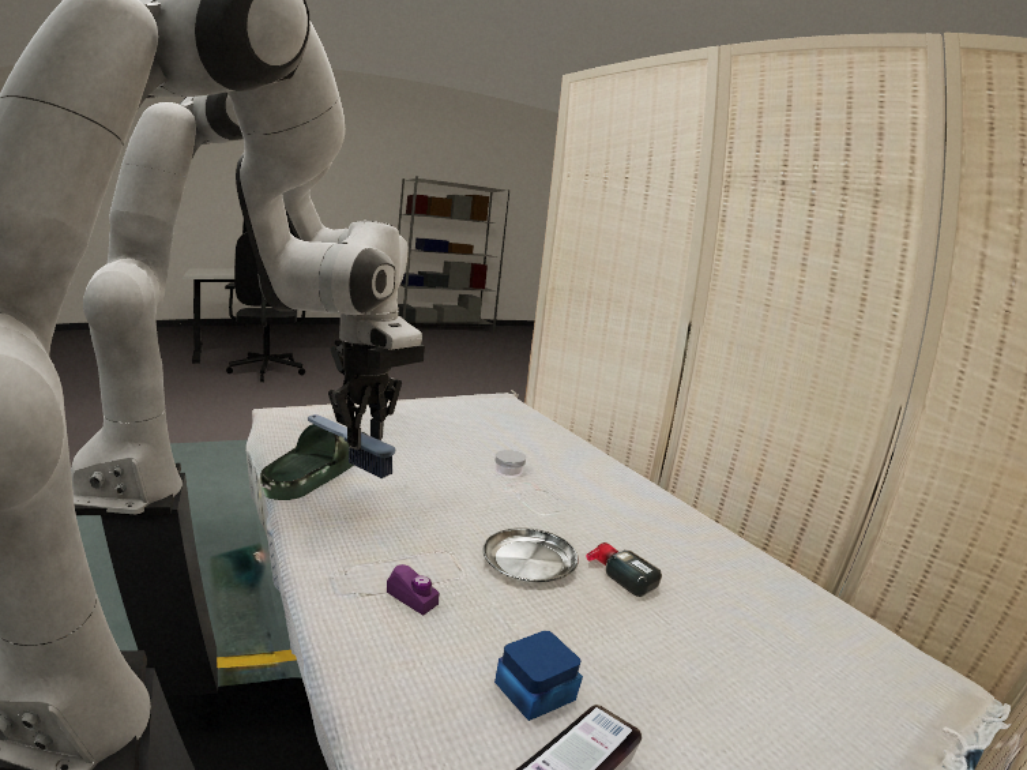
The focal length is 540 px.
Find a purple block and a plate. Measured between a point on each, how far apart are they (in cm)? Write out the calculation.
Purple block: at (413, 583), depth ≈ 63.0 cm
Plate: at (520, 544), depth ≈ 81.0 cm
Gap across the image ≈ 14.2 cm
Depth gap = 81.0 − 63.0 = 18.0 cm
Straight-line distance = √(gap across the image² + depth gap²) = √(14.2² + 18.0²) = 22.9 cm
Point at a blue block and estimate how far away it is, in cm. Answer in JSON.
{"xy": [540, 658], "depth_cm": 49.6}
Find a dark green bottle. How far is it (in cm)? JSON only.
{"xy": [643, 574], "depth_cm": 69.7}
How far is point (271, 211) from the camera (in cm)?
60.3
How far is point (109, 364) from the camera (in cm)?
66.7
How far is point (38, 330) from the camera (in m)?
0.305
